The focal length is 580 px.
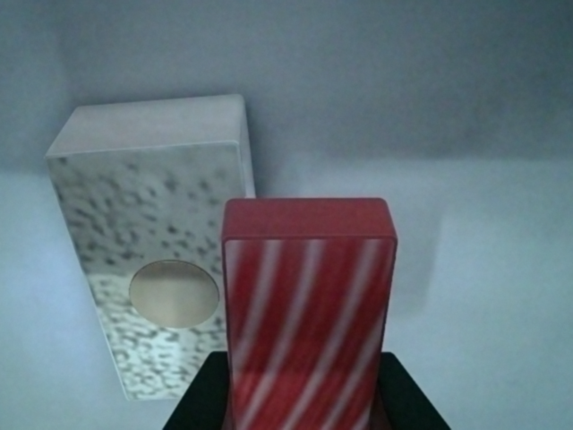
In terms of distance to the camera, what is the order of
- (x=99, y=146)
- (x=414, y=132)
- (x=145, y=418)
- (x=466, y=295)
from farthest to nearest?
1. (x=145, y=418)
2. (x=466, y=295)
3. (x=414, y=132)
4. (x=99, y=146)

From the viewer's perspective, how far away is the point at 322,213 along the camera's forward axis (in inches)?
3.34

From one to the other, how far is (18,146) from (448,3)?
97 millimetres

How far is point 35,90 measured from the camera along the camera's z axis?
0.400ft

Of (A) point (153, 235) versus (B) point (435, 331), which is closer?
(A) point (153, 235)

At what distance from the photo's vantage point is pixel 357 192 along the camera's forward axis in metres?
0.14

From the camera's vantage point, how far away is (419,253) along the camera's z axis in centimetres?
14.9

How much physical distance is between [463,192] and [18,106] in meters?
0.10

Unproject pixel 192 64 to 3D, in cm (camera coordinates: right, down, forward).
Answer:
(-2.0, -3.1, 12.0)

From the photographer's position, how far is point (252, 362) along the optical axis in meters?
0.09

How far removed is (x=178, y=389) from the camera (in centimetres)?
14.3

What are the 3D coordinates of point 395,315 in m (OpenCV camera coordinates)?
(0.030, 0.028, 0.162)

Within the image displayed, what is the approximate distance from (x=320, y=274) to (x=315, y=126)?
52 millimetres

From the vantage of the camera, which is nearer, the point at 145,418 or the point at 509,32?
the point at 509,32

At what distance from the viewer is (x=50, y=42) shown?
0.12 meters

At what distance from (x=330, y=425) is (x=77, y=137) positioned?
71mm

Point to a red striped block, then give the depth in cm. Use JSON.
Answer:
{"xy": [295, 287], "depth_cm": 8.5}

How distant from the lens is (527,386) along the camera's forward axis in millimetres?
180
